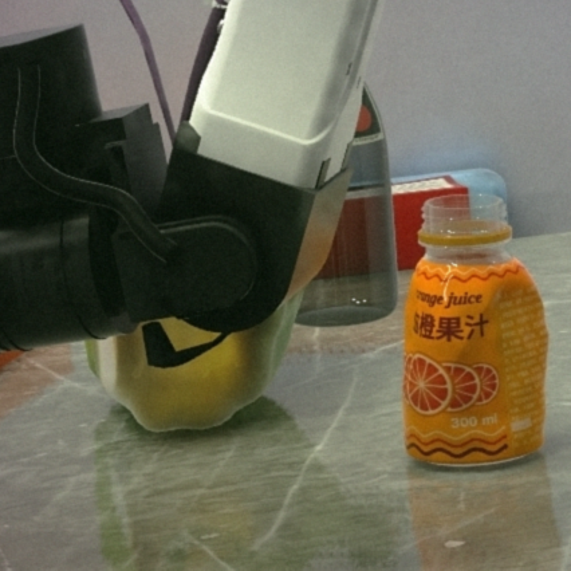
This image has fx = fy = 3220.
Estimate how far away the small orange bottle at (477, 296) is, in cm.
144.3
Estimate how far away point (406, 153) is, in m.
1.95
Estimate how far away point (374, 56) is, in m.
1.94
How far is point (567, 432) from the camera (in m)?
1.47
